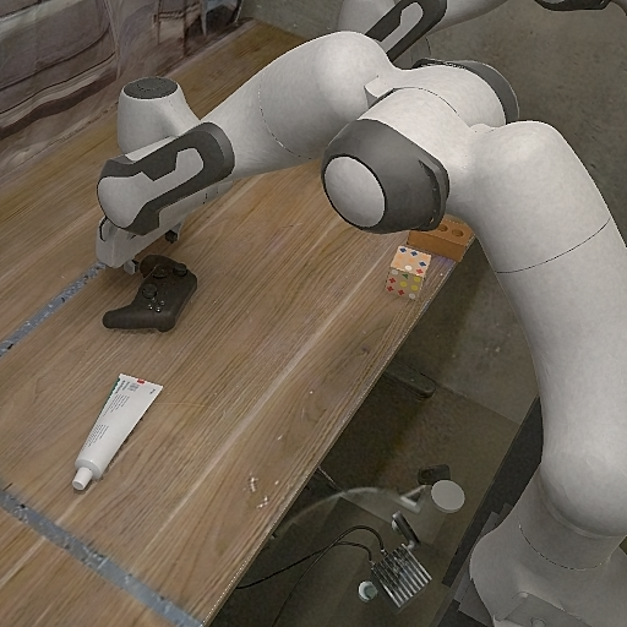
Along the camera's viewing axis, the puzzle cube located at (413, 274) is 1276 mm out.
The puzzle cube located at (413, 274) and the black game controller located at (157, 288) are 398 mm apart.
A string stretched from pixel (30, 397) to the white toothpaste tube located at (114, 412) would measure 126 mm.
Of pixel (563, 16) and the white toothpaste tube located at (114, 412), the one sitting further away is pixel (563, 16).
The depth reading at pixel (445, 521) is 2031 mm.
